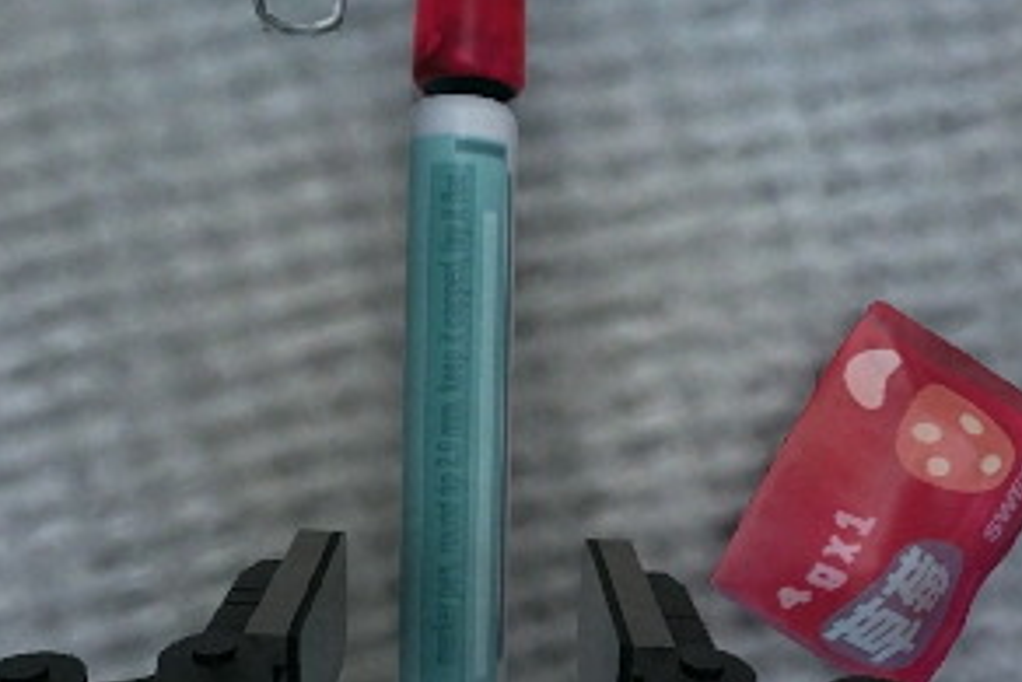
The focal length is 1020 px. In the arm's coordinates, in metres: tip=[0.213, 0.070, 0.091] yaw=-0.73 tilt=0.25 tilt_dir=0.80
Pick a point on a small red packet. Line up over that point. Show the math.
Small red packet: at (918, 452)
Spot straight below the gripper: (463, 589)
Error right in the image ≈ 0.072 m
Error up in the image ≈ 0.025 m
Image right, in the arm's axes = (cos(yaw), sin(yaw)) = (cos(-0.73), sin(-0.73)) = (0.745, -0.667)
Image up, in the arm's axes = (-sin(yaw), cos(yaw)) = (0.667, 0.745)
Move = error right × image right + error up × image up = 0.072 × (0.745, -0.667) + 0.025 × (0.667, 0.745) = (0.070, -0.029) m
New position = tip + move = (0.213, 0.070) + (0.070, -0.029) = (0.283, 0.041) m
Distance to move = √(0.070² + (-0.029)²) = 0.076 m
Lined up already (within 0.02 m)? 0.076 ≥ 0.02, so no
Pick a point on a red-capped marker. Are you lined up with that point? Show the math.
Red-capped marker: at (474, 208)
Spot straight below the gripper: (463, 589)
Error right in the image ≈ 0.000 m
Error up in the image ≈ 0.059 m
Image right, in the arm's axes = (cos(yaw), sin(yaw)) = (cos(-0.73), sin(-0.73)) = (0.745, -0.667)
Image up, in the arm's axes = (-sin(yaw), cos(yaw)) = (0.667, 0.745)
Move = error right × image right + error up × image up = 0.000 × (0.745, -0.667) + 0.059 × (0.667, 0.745) = (0.039, 0.044) m
New position = tip + move = (0.213, 0.070) + (0.039, 0.044) = (0.252, 0.114) m
Distance to move = √(0.039² + 0.044²) = 0.059 m
Lined up (within 0.02 m)? 0.059 ≥ 0.02, so no
